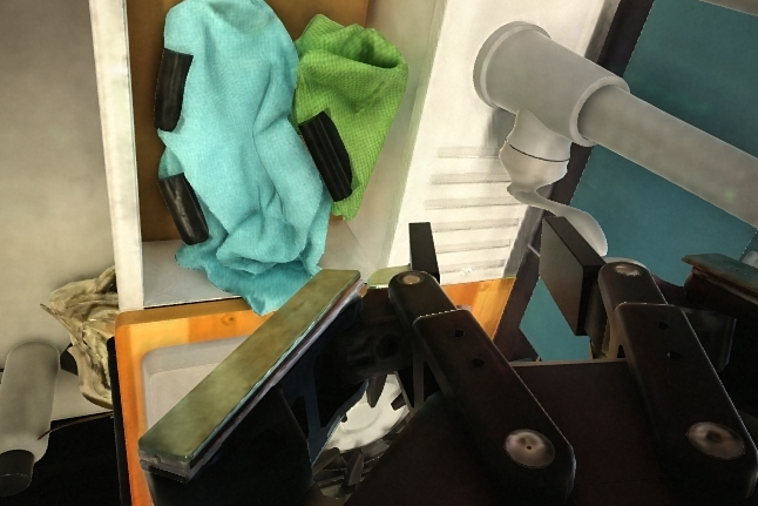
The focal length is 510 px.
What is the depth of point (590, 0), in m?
0.292
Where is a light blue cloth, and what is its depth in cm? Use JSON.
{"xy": [276, 203], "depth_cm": 30.9}
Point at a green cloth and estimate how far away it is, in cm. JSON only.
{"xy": [352, 75], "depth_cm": 26.2}
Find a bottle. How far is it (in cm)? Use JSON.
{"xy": [6, 439], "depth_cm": 73.4}
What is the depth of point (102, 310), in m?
0.814
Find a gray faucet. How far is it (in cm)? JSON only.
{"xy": [633, 117], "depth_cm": 21.1}
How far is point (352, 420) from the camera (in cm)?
38.2
